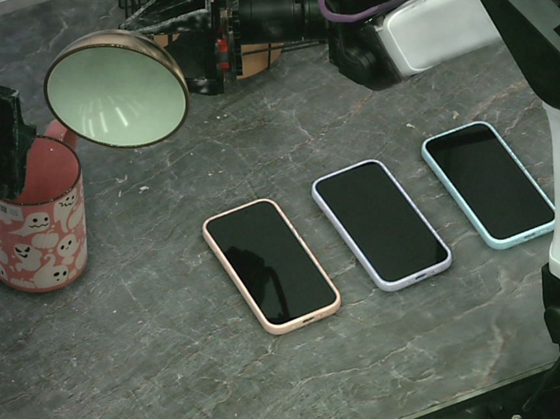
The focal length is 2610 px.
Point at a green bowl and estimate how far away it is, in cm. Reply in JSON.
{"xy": [110, 107], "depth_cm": 225.7}
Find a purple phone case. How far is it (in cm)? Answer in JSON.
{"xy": [340, 230], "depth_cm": 241.5}
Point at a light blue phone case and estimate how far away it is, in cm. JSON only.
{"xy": [462, 205], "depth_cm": 244.4}
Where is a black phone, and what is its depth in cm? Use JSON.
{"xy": [368, 192], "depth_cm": 244.7}
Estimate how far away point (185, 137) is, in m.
2.51
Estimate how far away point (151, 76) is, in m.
2.25
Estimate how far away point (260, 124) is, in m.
2.52
